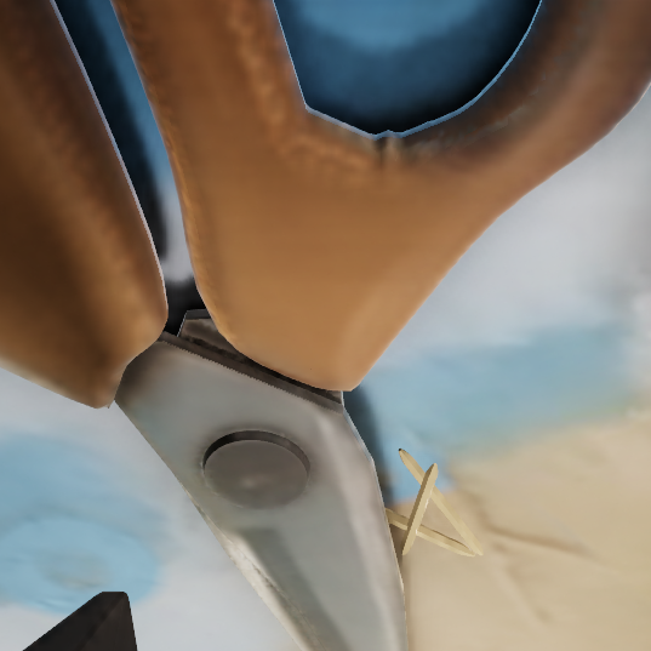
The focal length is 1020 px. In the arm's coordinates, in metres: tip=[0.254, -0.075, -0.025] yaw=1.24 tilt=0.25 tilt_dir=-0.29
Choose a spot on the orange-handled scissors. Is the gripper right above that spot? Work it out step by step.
Orange-handled scissors: at (337, 201)
Where the gripper would land: (395, 412)
Offset right in the image: about -0.005 m
Offset up in the image: about 0.044 m
Image right, in the arm's axes = (cos(yaw), sin(yaw)) = (cos(1.24), sin(1.24)) = (0.325, 0.946)
Image up, in the arm's axes = (-sin(yaw), cos(yaw)) = (-0.946, 0.325)
Move = offset right * image right + offset up * image up = -0.005 * (0.325, 0.946) + 0.044 * (-0.946, 0.325) = (-0.043, 0.010) m
Target = tip + move = (0.254, -0.075) + (-0.043, 0.010) = (0.211, -0.065) m
Distance to move = sqrt((-0.043)^2 + 0.010^2) = 0.044 m
Lined up (within 0.02 m)? 0.044 >= 0.02, so no
